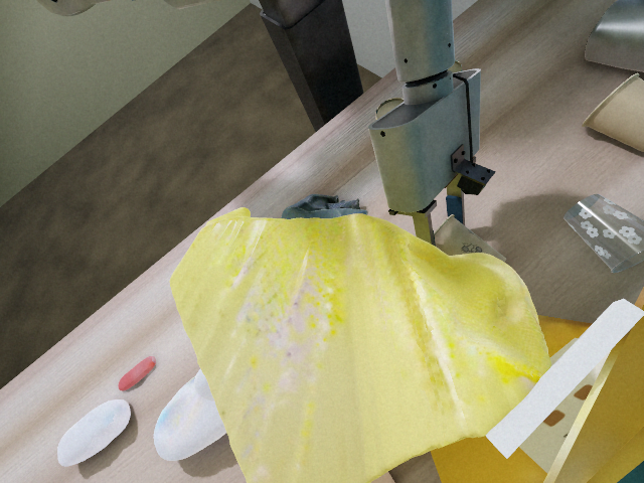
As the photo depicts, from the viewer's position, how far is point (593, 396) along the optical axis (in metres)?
0.115

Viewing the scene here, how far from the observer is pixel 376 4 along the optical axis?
1.292 meters

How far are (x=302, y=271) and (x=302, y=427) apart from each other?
107 mm

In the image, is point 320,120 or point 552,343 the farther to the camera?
point 320,120

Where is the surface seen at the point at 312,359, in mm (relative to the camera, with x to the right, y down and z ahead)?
(-7, 84, 203)

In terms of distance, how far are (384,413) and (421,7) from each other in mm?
299

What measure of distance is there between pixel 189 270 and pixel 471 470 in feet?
0.848

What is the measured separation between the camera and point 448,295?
16.2 centimetres

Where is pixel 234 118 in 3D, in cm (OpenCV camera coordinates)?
(-60.3, -85.4, 197.0)

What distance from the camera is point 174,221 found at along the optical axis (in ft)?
5.726

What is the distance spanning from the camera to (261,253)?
9.56 inches

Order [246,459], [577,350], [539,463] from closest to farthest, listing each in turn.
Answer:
[577,350] < [539,463] < [246,459]

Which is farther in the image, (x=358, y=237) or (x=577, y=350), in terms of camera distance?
(x=358, y=237)

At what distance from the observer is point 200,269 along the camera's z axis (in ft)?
0.839

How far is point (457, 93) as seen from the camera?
274mm

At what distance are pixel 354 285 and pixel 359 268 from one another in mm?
14

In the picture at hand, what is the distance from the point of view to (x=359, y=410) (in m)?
0.189
